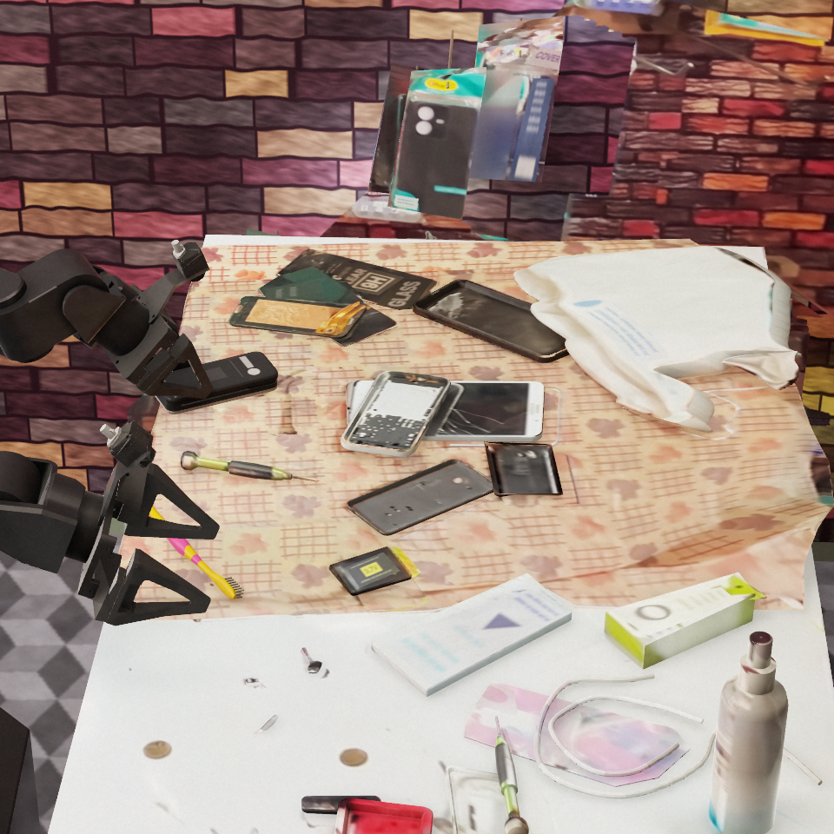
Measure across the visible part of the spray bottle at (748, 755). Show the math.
Actual span ~ 4.9 cm
Opposite edges: (714, 752), (781, 759)
Apparent span = sqrt((781 - 714)**2 + (759 - 752)**2) = 67 px
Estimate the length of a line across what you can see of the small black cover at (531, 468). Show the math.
Actual span ~ 6.4 cm
Opposite edges: (489, 469), (556, 468)
Apparent span = sqrt((556 - 489)**2 + (469 - 468)**2) = 67 px
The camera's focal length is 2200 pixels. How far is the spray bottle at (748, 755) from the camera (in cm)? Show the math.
Depth = focal length * actual span / apparent span = 2200 * 4.9 / 67 = 160.9 cm
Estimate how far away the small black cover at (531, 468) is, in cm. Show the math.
Depth = focal length * actual span / apparent span = 2200 * 6.4 / 67 = 210.1 cm
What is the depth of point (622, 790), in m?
1.694
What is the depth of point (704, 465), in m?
2.068
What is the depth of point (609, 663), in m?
1.827
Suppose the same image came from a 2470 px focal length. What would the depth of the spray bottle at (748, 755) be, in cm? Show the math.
Depth = focal length * actual span / apparent span = 2470 * 4.9 / 67 = 180.6 cm
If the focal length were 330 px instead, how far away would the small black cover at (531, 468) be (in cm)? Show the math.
Depth = focal length * actual span / apparent span = 330 * 6.4 / 67 = 31.5 cm
